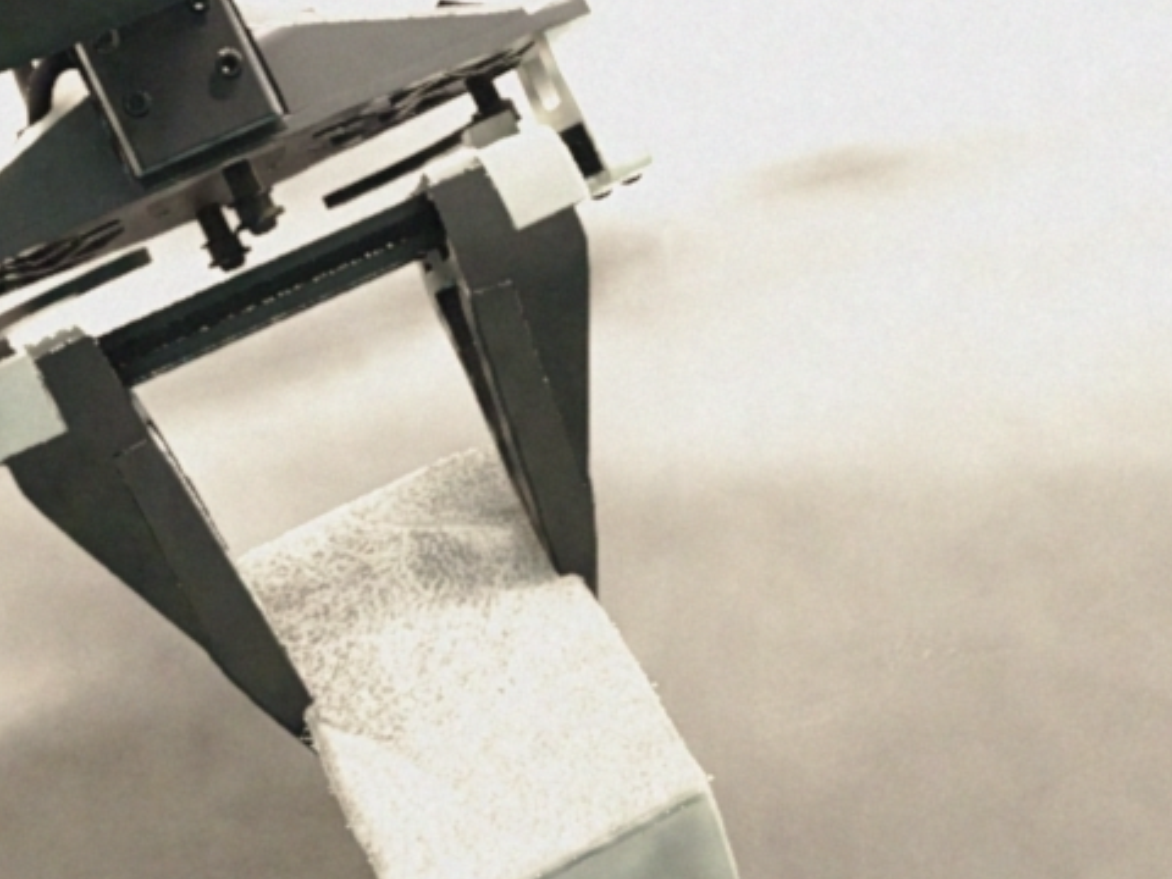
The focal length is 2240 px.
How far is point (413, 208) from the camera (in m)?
0.41
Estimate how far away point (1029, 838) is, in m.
0.45
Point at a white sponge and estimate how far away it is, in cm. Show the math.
Pixel: (543, 848)
Opposite edges: (338, 798), (629, 652)
Span in pixels = sqrt((629 - 338)**2 + (798 - 652)**2) = 326 px
Physical span ~ 5.8 cm
Distance from the camera = focal length * physical span / span in pixels = 2240 * 5.8 / 326 = 39.9 cm
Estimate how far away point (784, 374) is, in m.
0.55
